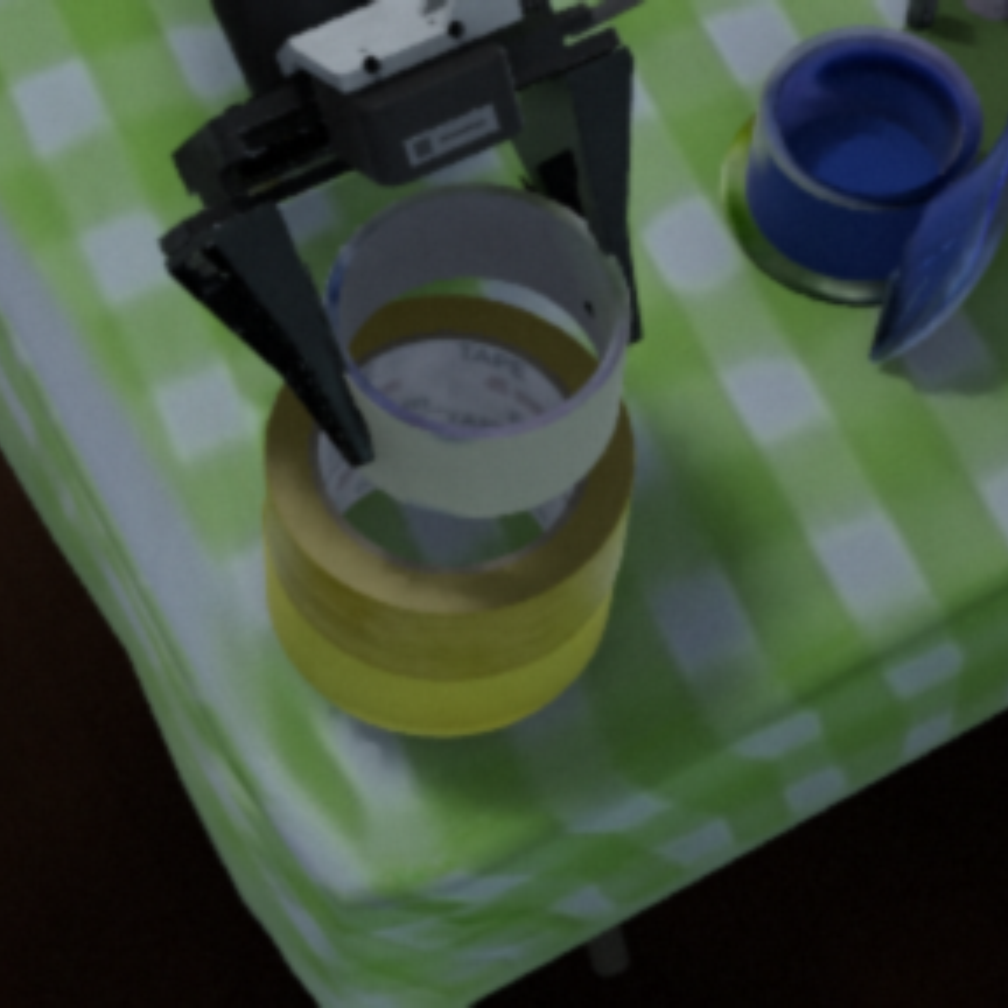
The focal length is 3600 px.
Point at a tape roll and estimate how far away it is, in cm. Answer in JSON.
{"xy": [491, 488], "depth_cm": 98.9}
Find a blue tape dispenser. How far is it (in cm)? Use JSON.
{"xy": [883, 222], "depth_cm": 114.0}
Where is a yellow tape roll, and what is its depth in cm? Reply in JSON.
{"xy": [320, 558], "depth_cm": 102.7}
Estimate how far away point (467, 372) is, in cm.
107.8
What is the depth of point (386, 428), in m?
0.98
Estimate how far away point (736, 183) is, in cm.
118.9
